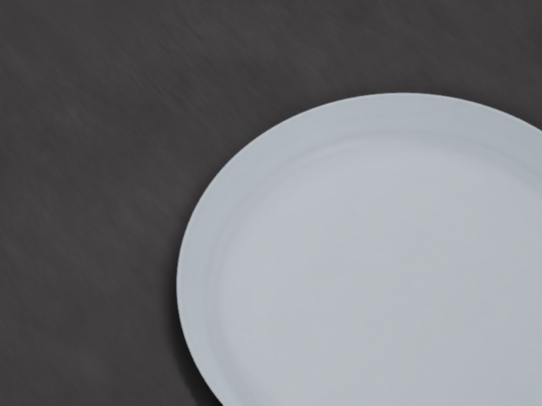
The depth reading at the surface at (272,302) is 48.2cm.
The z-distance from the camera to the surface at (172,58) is 57.3cm.
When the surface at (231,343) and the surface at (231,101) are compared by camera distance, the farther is the surface at (231,101).
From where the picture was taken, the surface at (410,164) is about 52.0cm away.
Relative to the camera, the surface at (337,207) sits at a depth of 50.8cm.
